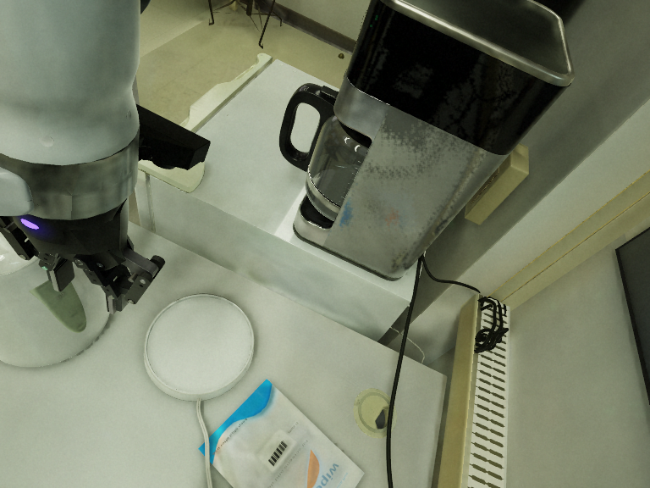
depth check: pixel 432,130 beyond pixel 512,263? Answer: no
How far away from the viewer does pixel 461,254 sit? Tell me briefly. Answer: The camera depth at pixel 461,254 is 667 mm.
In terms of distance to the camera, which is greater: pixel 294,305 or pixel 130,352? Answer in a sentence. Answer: When pixel 294,305 and pixel 130,352 are compared by camera distance, the farther is pixel 294,305.
